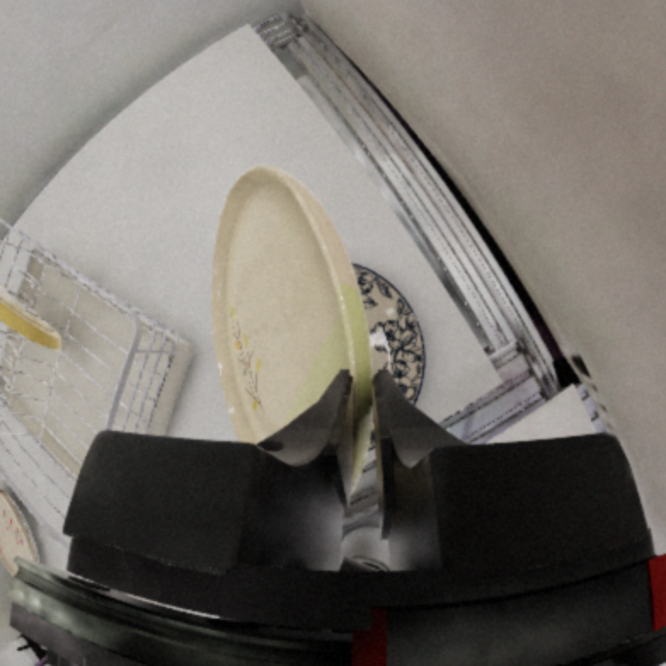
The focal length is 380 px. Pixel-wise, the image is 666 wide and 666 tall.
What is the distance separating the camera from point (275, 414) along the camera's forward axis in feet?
0.76

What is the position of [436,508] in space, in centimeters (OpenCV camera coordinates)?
(0.9, 1.5, 2.9)

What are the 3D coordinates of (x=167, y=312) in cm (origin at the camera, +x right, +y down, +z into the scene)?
(-22.3, -2.6, 47.8)

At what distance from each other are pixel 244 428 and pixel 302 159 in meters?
0.34

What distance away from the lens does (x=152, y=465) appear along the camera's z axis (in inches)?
1.29

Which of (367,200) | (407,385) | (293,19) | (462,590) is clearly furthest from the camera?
(293,19)

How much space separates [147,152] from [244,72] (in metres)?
0.20

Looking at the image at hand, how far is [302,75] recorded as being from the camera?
0.64 metres

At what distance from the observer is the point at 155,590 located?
2.5 cm

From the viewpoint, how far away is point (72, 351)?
19.62 inches

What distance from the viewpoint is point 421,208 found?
44.6 cm

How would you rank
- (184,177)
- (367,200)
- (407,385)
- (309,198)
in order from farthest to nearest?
(184,177) > (367,200) > (407,385) > (309,198)

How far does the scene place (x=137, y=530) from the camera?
28 millimetres

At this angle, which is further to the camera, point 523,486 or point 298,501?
point 298,501

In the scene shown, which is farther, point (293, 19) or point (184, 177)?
point (293, 19)

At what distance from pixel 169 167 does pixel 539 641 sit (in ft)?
2.02

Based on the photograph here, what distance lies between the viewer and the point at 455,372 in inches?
15.70

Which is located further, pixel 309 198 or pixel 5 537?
pixel 5 537

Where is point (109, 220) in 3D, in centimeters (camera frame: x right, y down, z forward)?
(-36.1, -17.5, 51.8)

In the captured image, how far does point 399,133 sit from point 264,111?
19.7 cm

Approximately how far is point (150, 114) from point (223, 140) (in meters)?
0.19

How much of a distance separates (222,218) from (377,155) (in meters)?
0.28

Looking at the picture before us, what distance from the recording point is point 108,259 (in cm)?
51.1
